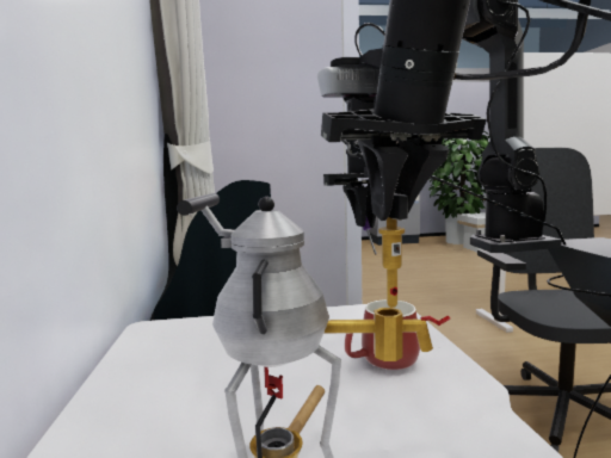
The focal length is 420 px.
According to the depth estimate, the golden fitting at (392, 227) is 38 cm from the camera.
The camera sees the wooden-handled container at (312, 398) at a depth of 47 cm.
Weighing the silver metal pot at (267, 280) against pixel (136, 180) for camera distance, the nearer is the silver metal pot at (267, 280).
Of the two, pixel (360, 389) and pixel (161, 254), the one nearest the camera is pixel (360, 389).
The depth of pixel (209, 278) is 114 cm.
